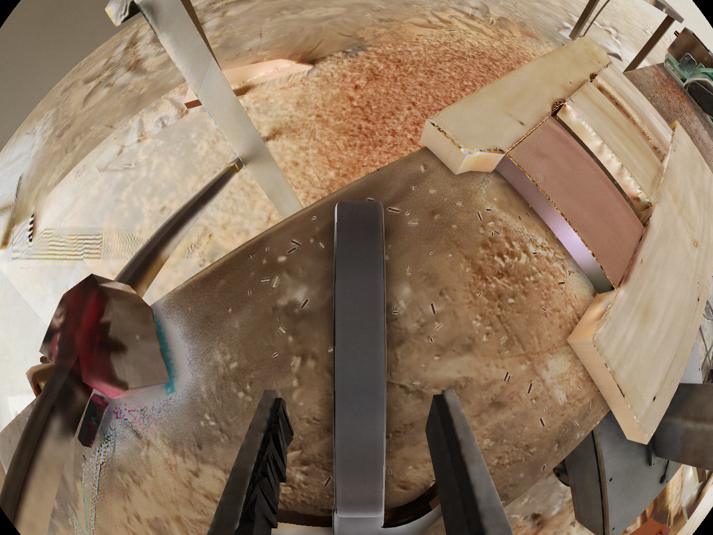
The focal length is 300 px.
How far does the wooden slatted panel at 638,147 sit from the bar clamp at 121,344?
That's roughly 507 mm.
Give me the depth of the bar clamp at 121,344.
That's 136 mm.
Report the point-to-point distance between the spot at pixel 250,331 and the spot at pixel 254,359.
~19 mm
